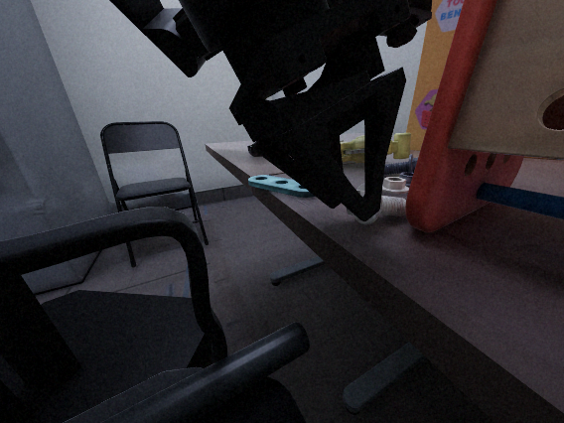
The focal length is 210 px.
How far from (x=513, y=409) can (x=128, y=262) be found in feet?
5.444

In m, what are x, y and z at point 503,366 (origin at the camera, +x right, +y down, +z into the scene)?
(0.077, 0.053, 0.069)

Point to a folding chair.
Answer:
(137,141)

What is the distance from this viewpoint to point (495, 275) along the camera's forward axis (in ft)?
0.348

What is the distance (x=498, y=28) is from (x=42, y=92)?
6.271 feet

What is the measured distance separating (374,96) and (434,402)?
0.916m

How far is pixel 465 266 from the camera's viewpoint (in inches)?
4.49

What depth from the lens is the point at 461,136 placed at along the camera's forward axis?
0.112 meters

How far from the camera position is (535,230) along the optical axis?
14.2 centimetres

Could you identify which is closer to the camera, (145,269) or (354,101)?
(354,101)

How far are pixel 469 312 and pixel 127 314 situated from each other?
870 mm

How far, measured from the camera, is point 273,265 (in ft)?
4.092

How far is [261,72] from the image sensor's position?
76 mm

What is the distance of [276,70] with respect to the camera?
0.224 ft

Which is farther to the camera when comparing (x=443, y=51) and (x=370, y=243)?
(x=443, y=51)

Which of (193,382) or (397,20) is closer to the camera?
(397,20)

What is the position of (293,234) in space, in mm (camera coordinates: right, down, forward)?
(101, 170, 1556)

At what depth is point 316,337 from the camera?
0.831 meters
